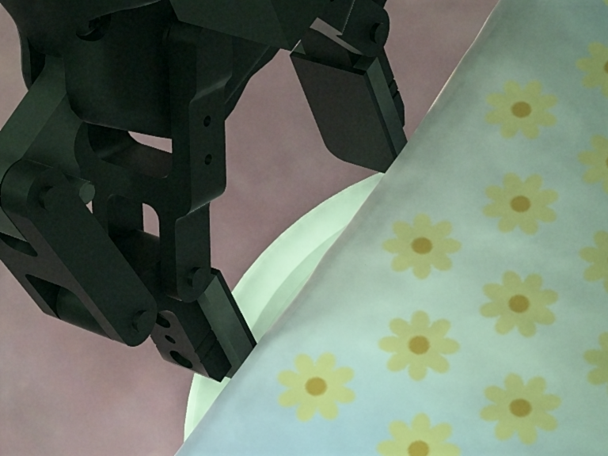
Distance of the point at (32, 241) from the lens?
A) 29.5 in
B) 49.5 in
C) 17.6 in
C
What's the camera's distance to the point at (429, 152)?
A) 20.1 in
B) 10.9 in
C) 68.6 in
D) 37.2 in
A
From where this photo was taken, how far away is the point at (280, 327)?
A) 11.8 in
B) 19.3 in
B
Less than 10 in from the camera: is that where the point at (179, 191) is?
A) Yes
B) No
B
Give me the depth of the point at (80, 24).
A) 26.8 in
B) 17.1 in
B
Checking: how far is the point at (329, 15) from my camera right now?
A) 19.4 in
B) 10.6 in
A
